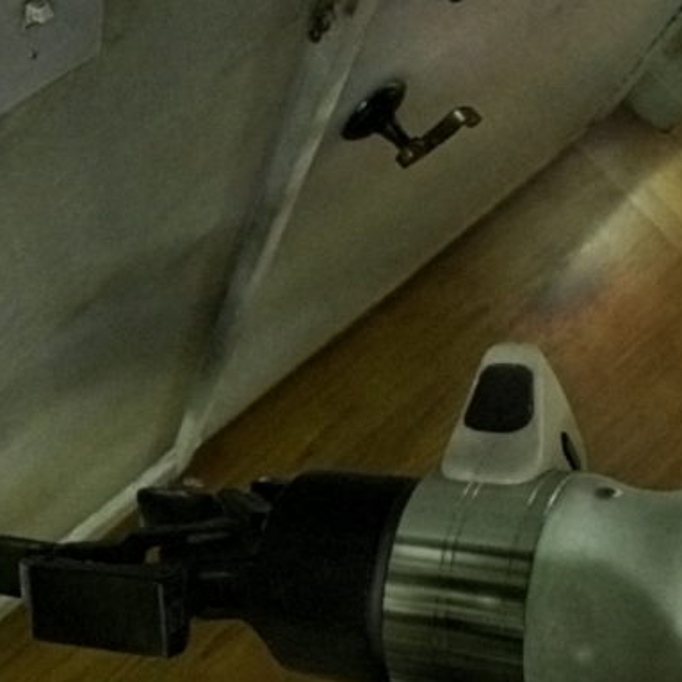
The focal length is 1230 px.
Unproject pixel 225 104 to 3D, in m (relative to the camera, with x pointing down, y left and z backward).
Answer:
(-0.146, 0.072, -0.761)

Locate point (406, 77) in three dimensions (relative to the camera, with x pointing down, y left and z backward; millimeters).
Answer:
(-217, -54, -1026)

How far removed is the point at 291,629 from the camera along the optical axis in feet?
1.355

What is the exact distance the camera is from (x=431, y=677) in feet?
1.248

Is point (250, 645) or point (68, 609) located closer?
point (68, 609)

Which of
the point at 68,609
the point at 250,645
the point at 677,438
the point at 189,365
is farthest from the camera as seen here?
the point at 677,438

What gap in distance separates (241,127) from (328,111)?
89 mm

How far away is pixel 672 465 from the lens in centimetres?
199.7

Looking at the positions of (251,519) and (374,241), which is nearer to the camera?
(251,519)

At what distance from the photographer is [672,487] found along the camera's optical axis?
198.4 centimetres

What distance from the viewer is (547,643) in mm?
358

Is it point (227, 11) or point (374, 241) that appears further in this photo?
point (374, 241)

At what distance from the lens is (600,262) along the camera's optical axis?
2101 mm

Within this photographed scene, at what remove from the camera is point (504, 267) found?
2057 millimetres

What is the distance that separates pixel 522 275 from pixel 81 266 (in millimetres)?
1348

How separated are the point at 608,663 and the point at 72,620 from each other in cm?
17.7

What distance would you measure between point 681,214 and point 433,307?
495 millimetres

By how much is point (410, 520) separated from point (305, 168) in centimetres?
60.3

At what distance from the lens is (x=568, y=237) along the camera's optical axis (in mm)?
2104

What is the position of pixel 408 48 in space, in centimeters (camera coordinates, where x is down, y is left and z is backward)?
(-22.6, -5.2, -96.3)

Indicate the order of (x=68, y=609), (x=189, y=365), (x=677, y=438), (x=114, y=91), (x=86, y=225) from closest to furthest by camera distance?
(x=68, y=609), (x=114, y=91), (x=86, y=225), (x=189, y=365), (x=677, y=438)

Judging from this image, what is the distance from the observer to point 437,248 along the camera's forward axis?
201.7 centimetres

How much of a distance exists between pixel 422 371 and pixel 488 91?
2.336 feet
